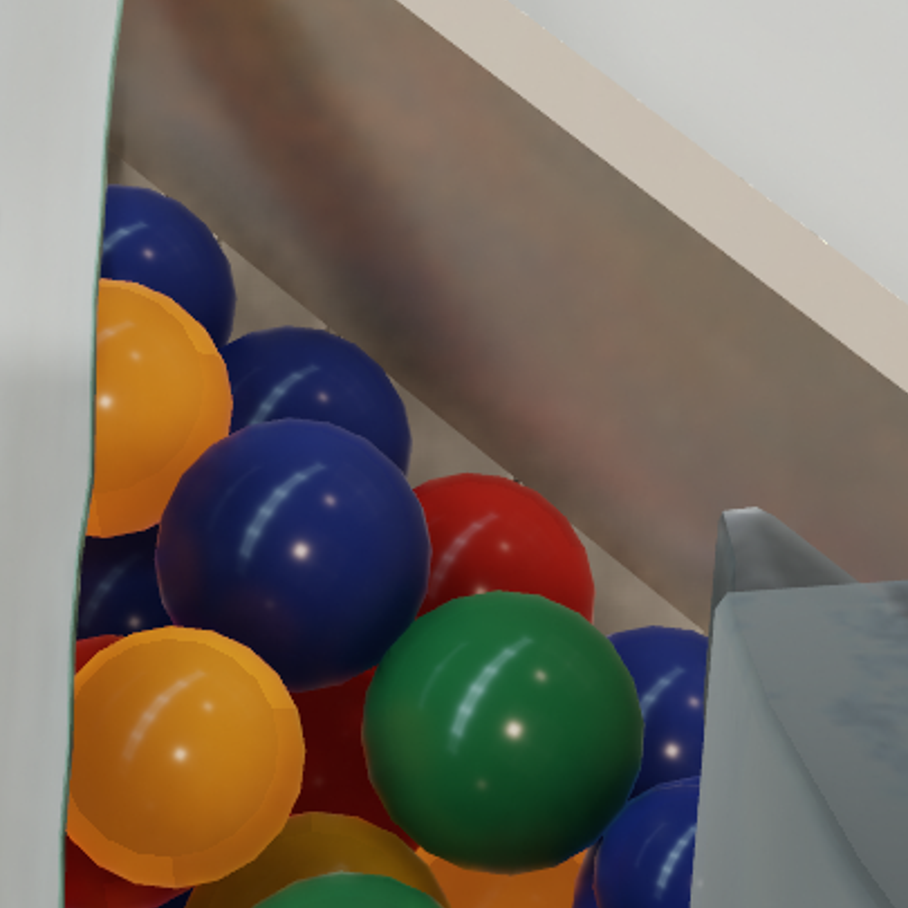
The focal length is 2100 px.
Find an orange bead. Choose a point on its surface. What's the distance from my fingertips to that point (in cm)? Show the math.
Where the fingertips would meet: at (296, 637), depth: about 8.2 cm
Orange bead: at (171, 725), depth: about 12.2 cm
Ahead = object depth - fingertip depth = 12.2 - 8.2 = 4.0 cm
Right of the fingertips: about -0.9 cm
Down from the fingertips: about 0.9 cm
Straight-line distance = sqrt(ahead^2 + right^2 + down^2) = sqrt(4.0^2 + (-0.9)^2 + 0.9^2) = 4.2 cm
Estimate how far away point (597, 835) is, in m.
0.137
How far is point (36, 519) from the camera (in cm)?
11.5
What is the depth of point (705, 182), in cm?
12.9
